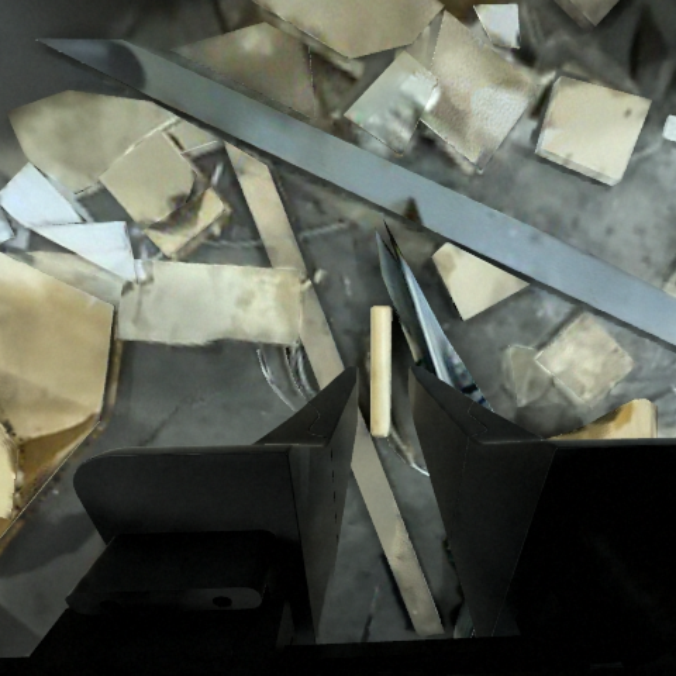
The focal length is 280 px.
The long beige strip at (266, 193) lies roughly 4.1 in from the fingertips.
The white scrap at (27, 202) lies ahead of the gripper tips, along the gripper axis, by 1.9 in.
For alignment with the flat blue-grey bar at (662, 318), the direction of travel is right.
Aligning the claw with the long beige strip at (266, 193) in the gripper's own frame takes 2.1 in left and 2.8 in up.
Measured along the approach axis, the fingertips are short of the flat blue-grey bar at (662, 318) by 1.5 in.
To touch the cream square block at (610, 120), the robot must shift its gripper 4.4 in right, 4.1 in up and 2.5 in forward.
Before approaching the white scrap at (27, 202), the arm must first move 6.4 in left and 2.6 in up.
